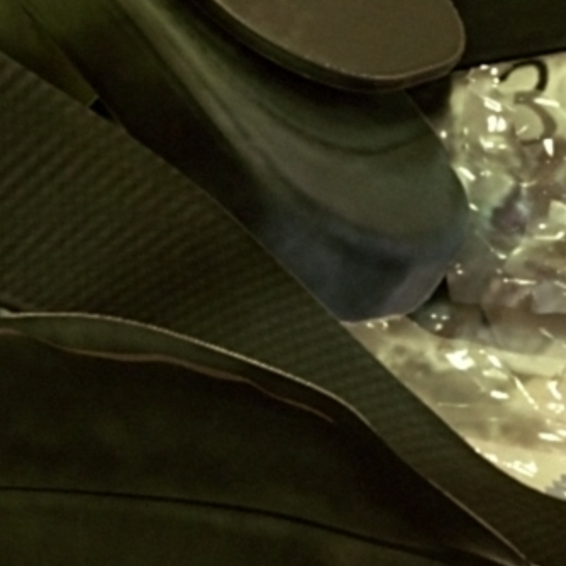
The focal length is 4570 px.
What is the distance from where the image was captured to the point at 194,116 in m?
0.571

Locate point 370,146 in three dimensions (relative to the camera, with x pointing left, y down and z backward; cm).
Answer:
(-1.1, -1.8, -58.9)

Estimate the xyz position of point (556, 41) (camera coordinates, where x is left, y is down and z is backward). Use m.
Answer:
(-0.036, -0.032, -0.609)

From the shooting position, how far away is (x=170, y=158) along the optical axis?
22.60 inches

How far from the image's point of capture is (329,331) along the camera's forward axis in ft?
1.740

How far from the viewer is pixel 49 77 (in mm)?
593

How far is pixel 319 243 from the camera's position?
0.569 metres

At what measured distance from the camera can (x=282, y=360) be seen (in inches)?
20.53

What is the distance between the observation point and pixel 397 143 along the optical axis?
0.593m

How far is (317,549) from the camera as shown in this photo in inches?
17.46

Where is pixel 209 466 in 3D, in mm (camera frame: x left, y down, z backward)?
(7, 18, -453)

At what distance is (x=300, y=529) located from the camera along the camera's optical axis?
0.445 metres
